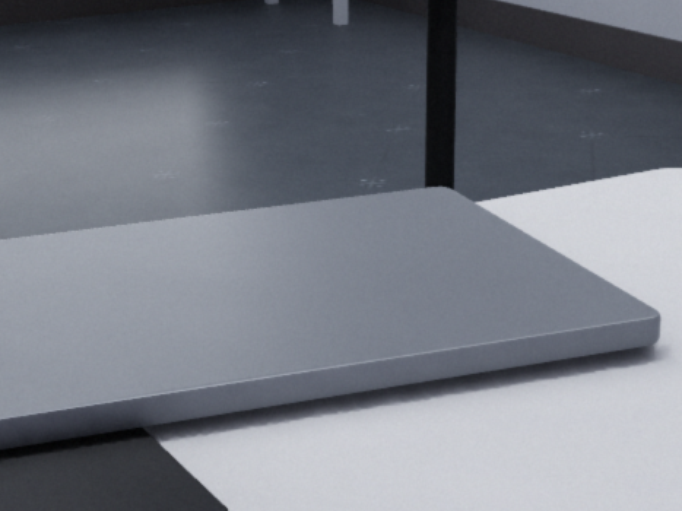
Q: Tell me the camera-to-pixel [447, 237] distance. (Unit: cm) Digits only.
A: 78.8
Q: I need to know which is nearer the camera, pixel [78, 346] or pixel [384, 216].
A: pixel [78, 346]
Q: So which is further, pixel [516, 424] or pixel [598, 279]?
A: pixel [598, 279]
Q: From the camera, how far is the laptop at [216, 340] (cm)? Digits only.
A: 64.3
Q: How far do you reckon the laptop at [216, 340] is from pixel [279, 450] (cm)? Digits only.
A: 8.1
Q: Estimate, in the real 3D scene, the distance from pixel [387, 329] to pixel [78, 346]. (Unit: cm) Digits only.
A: 15.0
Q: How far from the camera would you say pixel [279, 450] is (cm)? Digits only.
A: 58.2
